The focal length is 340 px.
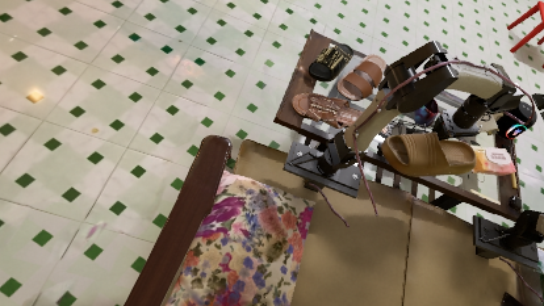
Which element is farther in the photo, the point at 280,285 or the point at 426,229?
the point at 426,229

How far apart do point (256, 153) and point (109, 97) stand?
0.73 m

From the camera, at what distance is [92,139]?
1358mm

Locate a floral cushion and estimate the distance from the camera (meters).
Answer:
(222, 273), 0.816 meters

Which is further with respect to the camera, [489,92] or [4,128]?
[4,128]

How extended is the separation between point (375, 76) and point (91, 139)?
105.8cm

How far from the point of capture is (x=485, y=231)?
3.259 feet

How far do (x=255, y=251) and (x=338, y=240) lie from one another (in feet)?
0.93

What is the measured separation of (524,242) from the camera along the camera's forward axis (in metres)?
0.94

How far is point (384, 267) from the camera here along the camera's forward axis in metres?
1.00

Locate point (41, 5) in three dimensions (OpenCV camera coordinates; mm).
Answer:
(-979, -637, 1592)

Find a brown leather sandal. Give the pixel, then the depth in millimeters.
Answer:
[308, 108], 1079 millimeters

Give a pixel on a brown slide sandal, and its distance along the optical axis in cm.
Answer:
[362,72], 120.6 cm

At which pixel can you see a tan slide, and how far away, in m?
[453, 155], 0.956 m

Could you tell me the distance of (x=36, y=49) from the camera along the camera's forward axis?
1486mm

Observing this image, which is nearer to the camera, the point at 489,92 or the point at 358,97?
the point at 489,92

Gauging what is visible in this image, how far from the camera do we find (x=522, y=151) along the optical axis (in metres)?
1.87

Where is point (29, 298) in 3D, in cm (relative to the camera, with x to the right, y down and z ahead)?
(-68.4, 41.6, 109.6)

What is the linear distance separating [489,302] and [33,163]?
5.113 feet

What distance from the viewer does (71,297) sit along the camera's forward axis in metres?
1.12

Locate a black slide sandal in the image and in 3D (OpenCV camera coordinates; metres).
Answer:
(326, 65), at (0.186, -0.293, 1.120)

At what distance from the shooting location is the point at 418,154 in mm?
896
